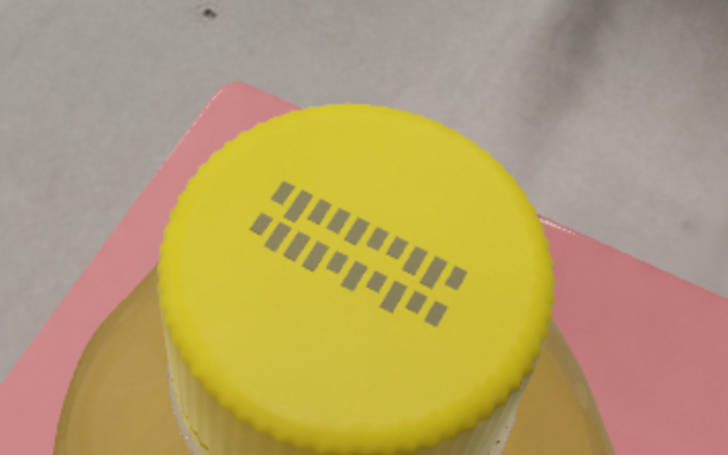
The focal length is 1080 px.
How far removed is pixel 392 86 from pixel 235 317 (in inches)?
16.76

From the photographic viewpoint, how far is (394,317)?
0.081m

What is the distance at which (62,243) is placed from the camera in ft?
1.461

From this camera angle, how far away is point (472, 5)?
0.528 m

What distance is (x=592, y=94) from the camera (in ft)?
1.655

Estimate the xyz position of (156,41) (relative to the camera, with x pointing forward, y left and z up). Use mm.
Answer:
(503, 98, 88)

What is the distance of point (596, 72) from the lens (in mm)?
511

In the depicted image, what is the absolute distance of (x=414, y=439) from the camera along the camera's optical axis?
0.253 feet

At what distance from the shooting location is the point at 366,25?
0.517 meters

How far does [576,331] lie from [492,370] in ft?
0.837

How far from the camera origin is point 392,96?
49.6cm

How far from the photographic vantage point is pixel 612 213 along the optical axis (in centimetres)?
47.3

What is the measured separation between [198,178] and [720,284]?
0.406m

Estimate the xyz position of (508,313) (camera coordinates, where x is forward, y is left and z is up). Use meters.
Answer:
(0.082, -0.011, -0.006)

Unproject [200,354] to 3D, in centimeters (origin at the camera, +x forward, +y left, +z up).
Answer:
(7.9, 1.2, -0.9)

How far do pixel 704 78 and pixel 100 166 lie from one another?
0.920ft
